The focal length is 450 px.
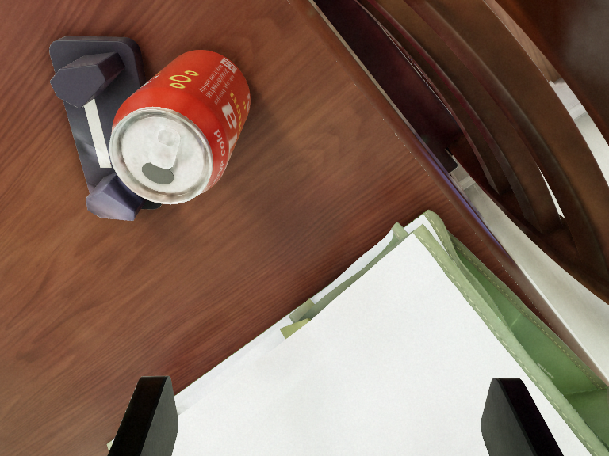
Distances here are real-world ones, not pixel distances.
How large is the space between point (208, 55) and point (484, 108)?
0.754 ft

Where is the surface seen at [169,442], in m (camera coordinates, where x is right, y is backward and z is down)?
(-0.035, -0.119, 0.056)

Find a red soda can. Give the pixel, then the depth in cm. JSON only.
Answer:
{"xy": [211, 96], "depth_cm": 25.7}

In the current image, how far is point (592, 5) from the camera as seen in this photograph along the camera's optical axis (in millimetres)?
170

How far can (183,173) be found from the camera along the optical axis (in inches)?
9.83

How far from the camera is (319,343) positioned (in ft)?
1.35

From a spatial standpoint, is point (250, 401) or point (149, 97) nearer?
point (149, 97)

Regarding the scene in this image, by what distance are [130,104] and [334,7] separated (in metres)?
0.45

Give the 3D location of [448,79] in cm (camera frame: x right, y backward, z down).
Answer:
(12.1, -38.2, -12.5)

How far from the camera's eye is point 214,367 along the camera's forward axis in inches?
20.30

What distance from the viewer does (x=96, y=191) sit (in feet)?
1.14

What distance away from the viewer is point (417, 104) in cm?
66.4

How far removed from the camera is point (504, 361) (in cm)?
32.5

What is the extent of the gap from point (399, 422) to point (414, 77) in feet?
1.52

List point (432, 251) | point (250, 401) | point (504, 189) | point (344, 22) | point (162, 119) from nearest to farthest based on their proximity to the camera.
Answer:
point (162, 119)
point (432, 251)
point (250, 401)
point (504, 189)
point (344, 22)

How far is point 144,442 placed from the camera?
101 mm

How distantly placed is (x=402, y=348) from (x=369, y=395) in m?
0.06

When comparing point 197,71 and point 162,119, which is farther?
point 197,71
